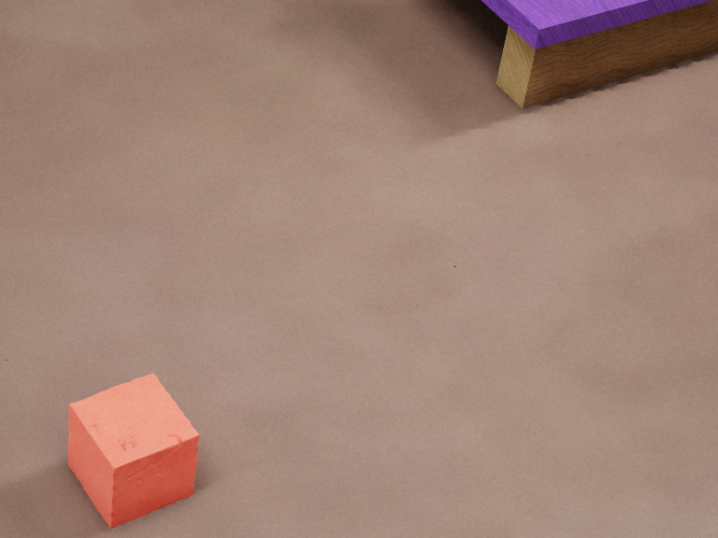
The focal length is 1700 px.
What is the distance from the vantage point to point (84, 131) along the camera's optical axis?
1.377 m

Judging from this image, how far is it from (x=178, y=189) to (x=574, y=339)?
33.2cm

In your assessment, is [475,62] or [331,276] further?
[475,62]

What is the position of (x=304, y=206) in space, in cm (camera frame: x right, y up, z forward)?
(-4.3, 4.9, 133.9)

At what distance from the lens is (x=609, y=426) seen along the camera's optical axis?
1197 mm

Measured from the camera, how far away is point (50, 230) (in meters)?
1.284

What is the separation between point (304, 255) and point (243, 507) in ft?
0.834

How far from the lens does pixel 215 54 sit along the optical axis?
147.8cm

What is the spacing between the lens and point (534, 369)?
123.2 centimetres

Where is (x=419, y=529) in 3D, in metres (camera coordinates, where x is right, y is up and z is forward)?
(0.039, -0.170, 1.109)

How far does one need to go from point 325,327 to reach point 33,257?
0.223 meters

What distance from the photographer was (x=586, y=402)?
1.213 metres

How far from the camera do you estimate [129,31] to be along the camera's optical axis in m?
1.488

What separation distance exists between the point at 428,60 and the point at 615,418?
0.440 m

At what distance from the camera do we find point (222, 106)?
142.4 cm

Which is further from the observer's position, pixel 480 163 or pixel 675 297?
pixel 480 163

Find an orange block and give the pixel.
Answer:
(128, 472)

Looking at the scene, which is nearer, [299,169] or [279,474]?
[279,474]
